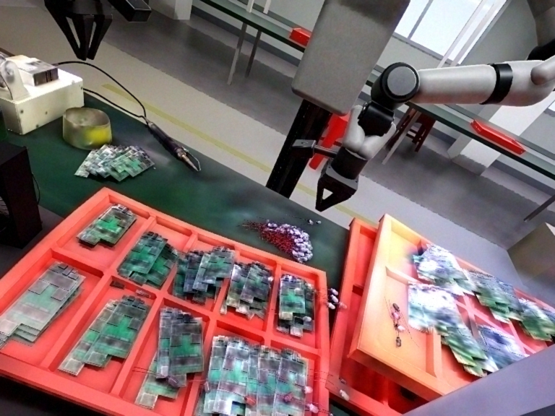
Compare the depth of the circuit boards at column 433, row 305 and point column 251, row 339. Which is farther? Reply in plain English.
Probably the circuit boards at column 433, row 305.

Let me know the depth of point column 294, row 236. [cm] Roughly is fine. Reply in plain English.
I'd estimate 58 centimeters.

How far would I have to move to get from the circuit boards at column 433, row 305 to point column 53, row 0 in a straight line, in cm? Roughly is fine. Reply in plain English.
Estimated: 73 centimeters.

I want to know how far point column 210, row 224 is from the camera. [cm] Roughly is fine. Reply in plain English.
Depth: 53 centimeters.

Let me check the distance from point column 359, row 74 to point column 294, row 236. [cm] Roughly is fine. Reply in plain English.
Somewhere around 42 centimeters.

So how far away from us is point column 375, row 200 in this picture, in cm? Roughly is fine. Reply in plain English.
Point column 375, row 200 sits about 242 centimeters away.

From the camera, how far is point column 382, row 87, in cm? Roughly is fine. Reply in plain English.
Around 46 centimeters.

